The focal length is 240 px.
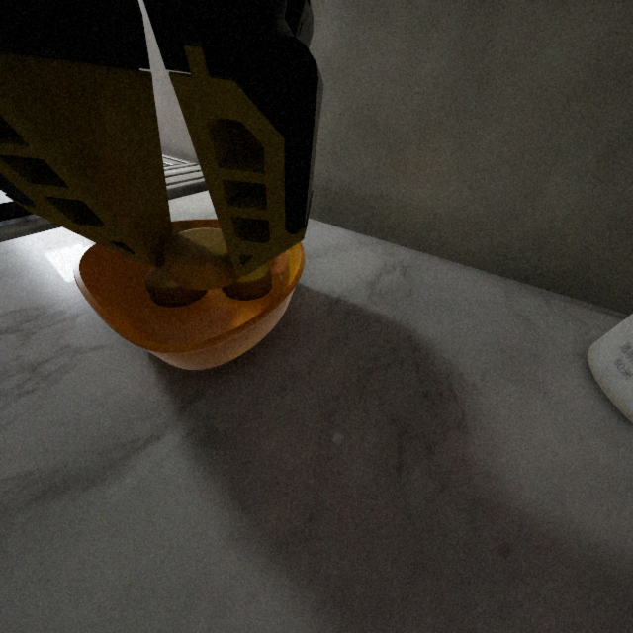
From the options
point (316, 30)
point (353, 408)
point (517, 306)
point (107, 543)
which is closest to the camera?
point (107, 543)

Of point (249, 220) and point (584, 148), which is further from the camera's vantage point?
point (584, 148)

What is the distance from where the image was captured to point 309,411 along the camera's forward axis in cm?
9.8

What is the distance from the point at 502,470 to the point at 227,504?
96 mm

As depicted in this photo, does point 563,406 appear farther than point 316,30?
No

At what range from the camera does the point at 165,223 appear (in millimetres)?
95

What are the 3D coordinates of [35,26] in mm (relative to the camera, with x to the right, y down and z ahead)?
(-58, -59, 49)

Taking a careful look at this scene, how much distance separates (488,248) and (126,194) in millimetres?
292

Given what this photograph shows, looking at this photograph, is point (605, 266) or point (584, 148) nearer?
point (584, 148)

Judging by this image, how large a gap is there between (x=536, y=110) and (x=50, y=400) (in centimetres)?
33.9

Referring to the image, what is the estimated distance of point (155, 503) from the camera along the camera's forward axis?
0.238 feet

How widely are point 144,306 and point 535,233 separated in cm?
31.5

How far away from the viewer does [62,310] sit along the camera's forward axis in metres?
0.13

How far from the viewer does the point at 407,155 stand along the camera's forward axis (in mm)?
237

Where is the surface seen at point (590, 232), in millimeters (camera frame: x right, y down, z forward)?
(231, -70, 203)

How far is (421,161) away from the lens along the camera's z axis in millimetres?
234

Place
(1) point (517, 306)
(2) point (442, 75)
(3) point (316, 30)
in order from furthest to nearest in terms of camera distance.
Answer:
(3) point (316, 30), (2) point (442, 75), (1) point (517, 306)

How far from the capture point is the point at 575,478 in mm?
88

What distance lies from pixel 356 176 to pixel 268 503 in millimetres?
298

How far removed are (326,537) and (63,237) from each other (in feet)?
0.83

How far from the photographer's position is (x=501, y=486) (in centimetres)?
8.4

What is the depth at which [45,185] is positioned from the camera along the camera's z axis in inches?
2.46

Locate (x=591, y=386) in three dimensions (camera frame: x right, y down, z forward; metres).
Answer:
(0.136, 0.034, 0.119)
